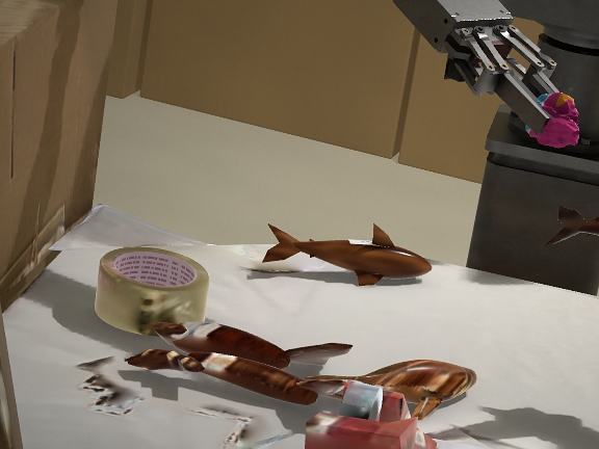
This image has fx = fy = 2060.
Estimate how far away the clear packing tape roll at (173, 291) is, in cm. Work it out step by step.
True span ~ 10.5 cm
Opposite edges: (96, 284), (206, 298)
Span in pixels = sqrt((206 - 96)**2 + (298 - 284)**2) = 111 px
Distance from the camera = focal length * true span / span in pixels = 2060 * 10.5 / 111 = 194.9 cm
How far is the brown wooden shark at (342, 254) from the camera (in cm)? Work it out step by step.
True span ~ 16.6 cm
Opposite edges: (266, 254), (417, 254)
Span in pixels = 417 - 266 = 151 px
Distance from the camera = focal length * true span / span in pixels = 2060 * 16.6 / 151 = 226.5 cm
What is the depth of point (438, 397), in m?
1.90
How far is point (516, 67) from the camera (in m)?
2.01
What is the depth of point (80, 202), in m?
2.24
